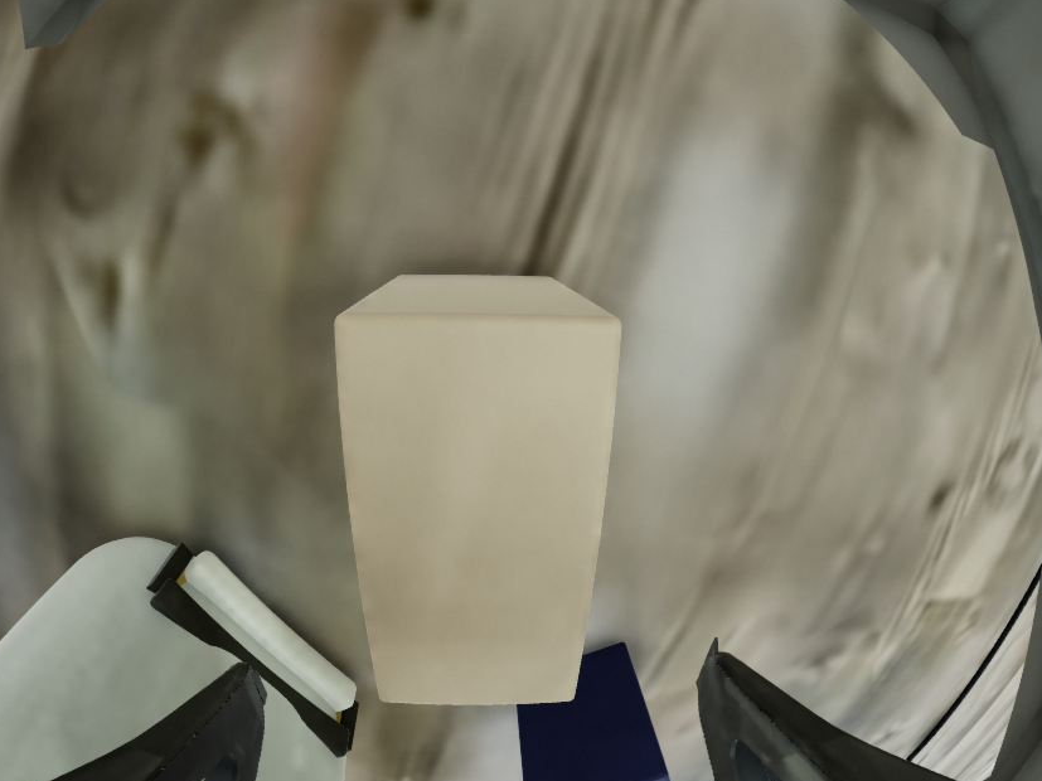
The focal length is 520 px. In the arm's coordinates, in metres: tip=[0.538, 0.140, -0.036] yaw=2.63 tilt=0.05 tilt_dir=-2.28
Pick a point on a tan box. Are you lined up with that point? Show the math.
Tan box: pixel (536, 367)
Going straight down, the gripper lands at: (480, 606)
Gap right in the picture ≈ 0.011 m
Gap up in the picture ≈ 0.060 m
Picture right, in the arm's axes = (cos(yaw), sin(yaw)) = (cos(2.63), sin(2.63)) = (-0.872, 0.490)
Picture up, in the arm's axes = (-sin(yaw), cos(yaw)) = (-0.490, -0.872)
Move = gap right × picture right + gap up × picture up = 0.011 × (-0.872, 0.490) + 0.060 × (-0.490, -0.872) = (-0.039, -0.047) m
Target = tip + move = (0.538, 0.140) + (-0.039, -0.047) = (0.499, 0.093) m
Length of the move = √((-0.039)² + (-0.047)²) = 0.061 m
Lined up (within 0.02 m)? 0.061 ≥ 0.02, so no
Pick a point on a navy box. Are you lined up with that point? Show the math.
Navy box: pixel (575, 756)
Going straight down, the gripper lands at: (480, 606)
Gap right in the picture ≈ 0.041 m
Gap up in the picture ≈ -0.122 m
Picture right, in the arm's axes = (cos(yaw), sin(yaw)) = (cos(2.63), sin(2.63)) = (-0.872, 0.490)
Picture up, in the arm's axes = (-sin(yaw), cos(yaw)) = (-0.490, -0.872)
Move = gap right × picture right + gap up × picture up = 0.041 × (-0.872, 0.490) + (-0.122) × (-0.490, -0.872) = (0.024, 0.126) m
Target = tip + move = (0.538, 0.140) + (0.024, 0.126) = (0.562, 0.266) m
Length of the move = √(0.024² + 0.126²) = 0.128 m
Lined up (within 0.02 m)? 0.128 ≥ 0.02, so no
